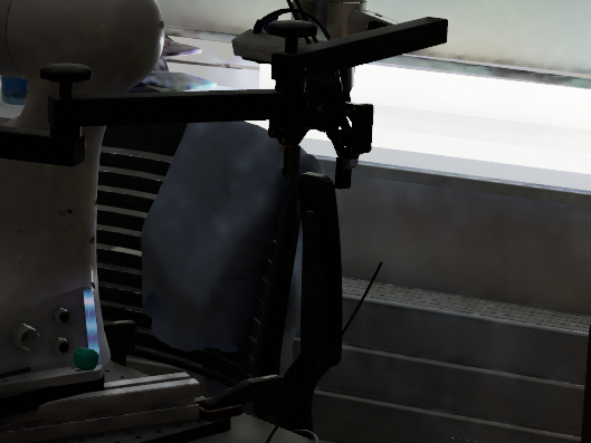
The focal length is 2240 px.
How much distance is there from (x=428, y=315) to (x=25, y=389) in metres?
1.128

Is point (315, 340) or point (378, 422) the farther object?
point (378, 422)

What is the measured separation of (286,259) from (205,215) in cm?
17.0

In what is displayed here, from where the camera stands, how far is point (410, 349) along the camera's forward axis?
3173 millimetres

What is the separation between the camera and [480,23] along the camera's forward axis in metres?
3.559

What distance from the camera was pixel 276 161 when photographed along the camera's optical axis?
2777 millimetres

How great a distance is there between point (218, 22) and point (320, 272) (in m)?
1.154

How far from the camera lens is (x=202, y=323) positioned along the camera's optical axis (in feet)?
9.061

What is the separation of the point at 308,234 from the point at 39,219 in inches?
23.95

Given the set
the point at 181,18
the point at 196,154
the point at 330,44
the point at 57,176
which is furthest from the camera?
the point at 181,18

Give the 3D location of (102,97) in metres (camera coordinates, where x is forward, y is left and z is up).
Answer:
(1.578, 0.136, 0.088)

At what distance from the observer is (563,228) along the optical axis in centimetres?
317.8

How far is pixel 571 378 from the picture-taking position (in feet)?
10.112

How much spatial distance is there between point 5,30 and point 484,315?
3.957ft

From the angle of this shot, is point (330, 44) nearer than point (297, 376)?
Yes

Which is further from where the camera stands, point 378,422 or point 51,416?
point 378,422

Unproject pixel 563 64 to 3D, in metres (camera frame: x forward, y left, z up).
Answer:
(3.517, -0.422, 0.248)

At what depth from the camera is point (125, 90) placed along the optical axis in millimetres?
2100

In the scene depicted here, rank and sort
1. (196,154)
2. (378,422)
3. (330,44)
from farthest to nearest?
(378,422) > (196,154) > (330,44)

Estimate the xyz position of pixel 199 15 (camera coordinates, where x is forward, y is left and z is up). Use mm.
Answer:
(3761, 162, 348)

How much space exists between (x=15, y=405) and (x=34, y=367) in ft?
0.174

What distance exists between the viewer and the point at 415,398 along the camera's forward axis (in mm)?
3186

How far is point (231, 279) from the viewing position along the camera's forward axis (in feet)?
9.030
